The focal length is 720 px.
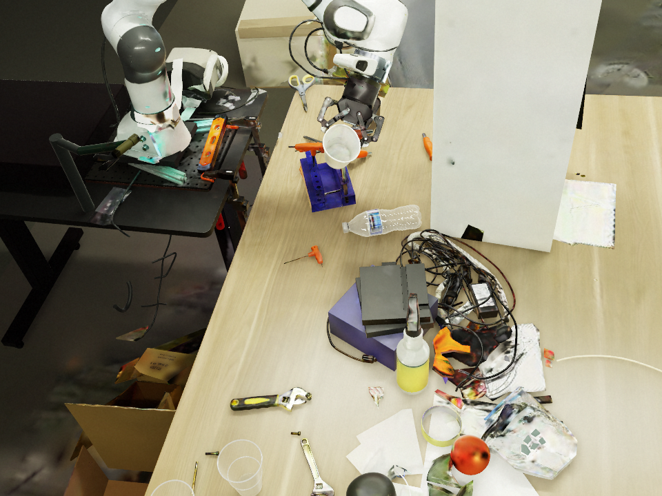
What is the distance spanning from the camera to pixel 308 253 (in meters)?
1.85

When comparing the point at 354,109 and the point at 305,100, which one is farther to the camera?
the point at 305,100

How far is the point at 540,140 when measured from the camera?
156.0 centimetres

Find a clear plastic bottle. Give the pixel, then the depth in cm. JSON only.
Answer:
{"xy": [402, 215], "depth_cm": 184.5}

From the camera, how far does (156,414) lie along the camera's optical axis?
1.93 metres

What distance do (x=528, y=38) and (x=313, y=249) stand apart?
0.74 meters

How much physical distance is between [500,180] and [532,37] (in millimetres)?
377

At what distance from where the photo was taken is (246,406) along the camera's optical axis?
5.127ft

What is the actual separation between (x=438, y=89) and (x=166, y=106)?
0.73 metres

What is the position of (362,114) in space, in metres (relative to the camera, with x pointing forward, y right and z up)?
(1.621, 0.070, 0.301)

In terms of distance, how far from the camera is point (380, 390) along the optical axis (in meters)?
1.58

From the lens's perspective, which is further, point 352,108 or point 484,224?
point 484,224

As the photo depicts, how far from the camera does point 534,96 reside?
1485 mm

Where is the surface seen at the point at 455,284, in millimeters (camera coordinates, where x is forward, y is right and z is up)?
(1732, 295, -88)

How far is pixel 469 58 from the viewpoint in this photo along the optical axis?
4.805ft

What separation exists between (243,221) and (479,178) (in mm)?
687

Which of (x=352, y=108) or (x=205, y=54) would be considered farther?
(x=205, y=54)

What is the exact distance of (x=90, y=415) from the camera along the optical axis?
6.484 feet
